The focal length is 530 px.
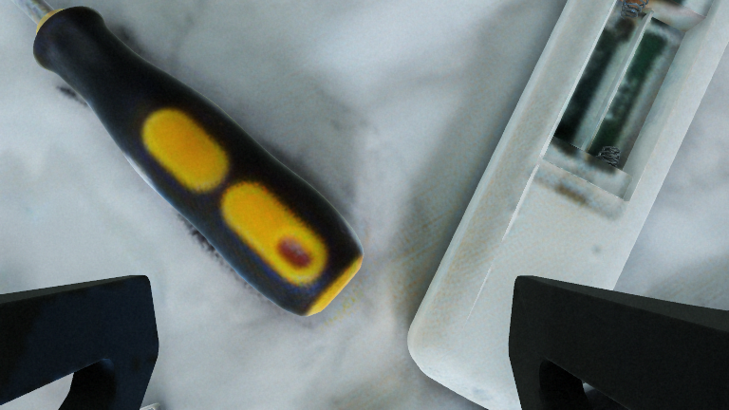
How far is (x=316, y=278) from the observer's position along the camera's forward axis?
4.61 inches

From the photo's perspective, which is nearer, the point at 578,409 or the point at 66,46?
the point at 578,409

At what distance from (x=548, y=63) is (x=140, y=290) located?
0.11 metres

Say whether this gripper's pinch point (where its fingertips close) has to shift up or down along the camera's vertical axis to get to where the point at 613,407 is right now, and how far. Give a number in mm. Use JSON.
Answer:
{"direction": "down", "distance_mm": 33}

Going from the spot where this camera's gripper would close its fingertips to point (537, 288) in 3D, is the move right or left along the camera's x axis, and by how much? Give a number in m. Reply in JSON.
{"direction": "right", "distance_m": 0.029}

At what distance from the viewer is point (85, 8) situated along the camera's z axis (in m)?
0.14

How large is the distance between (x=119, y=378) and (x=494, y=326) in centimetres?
8.0

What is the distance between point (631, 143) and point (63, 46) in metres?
0.15

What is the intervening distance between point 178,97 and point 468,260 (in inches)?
3.09

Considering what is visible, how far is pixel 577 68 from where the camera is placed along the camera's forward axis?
0.13m

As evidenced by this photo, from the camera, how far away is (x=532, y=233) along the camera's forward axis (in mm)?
124

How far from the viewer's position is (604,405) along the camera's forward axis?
13.1 cm

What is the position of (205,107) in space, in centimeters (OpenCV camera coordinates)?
(-3.8, -2.3, 12.8)

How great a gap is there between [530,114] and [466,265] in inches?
1.60

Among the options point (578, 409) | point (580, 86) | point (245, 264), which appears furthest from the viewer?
point (580, 86)

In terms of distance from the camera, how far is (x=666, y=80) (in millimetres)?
140

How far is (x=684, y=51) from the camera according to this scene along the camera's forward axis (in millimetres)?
138

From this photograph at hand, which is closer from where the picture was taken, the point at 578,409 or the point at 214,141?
the point at 578,409

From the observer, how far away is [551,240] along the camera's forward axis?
0.12 meters

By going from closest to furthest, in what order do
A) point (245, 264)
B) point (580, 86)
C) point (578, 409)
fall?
point (578, 409)
point (245, 264)
point (580, 86)

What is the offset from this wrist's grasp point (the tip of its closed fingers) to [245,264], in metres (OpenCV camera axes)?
(-0.022, -0.004, 0.034)

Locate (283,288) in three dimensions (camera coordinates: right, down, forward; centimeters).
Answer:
(-1.8, 1.9, 11.9)

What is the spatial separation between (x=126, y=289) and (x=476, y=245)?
78 millimetres

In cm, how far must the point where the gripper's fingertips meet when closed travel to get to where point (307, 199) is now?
4.2

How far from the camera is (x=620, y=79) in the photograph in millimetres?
137

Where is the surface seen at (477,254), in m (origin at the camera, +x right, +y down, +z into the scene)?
(0.026, 0.012, 0.124)
